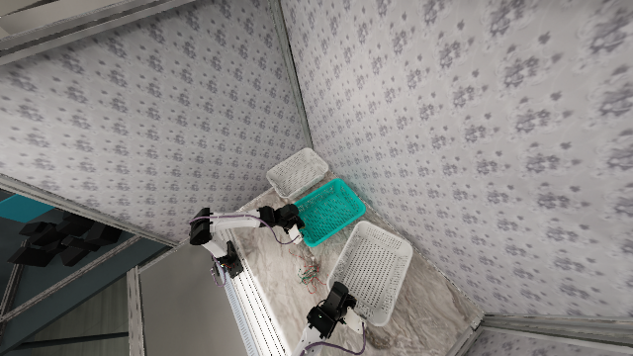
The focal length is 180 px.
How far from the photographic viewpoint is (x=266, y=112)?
94.6 centimetres

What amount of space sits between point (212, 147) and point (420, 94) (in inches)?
34.52

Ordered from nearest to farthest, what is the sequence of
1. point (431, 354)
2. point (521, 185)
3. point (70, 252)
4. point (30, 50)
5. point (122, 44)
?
point (521, 185) → point (30, 50) → point (122, 44) → point (431, 354) → point (70, 252)

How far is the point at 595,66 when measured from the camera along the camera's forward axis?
23.9 centimetres

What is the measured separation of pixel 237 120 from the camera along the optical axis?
2.894 ft

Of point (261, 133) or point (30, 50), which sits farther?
point (261, 133)

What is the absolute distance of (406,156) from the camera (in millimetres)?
608

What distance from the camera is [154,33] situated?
565 mm

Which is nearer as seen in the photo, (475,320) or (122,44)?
(122,44)

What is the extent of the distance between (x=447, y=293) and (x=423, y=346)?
228 mm

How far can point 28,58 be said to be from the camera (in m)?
0.467

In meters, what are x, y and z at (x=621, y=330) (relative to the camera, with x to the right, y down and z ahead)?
(0.590, 0.295, 0.357)

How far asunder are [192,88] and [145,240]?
111.1 cm

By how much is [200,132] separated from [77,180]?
435 millimetres

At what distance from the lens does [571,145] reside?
0.297m

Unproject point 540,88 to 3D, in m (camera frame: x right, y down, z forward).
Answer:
(0.350, -0.140, 0.289)

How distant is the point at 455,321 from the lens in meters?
0.732

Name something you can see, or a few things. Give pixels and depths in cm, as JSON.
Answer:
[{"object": "teal basket", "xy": [338, 191], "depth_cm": 112.6}, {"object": "white basket", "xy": [405, 255], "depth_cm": 82.6}]
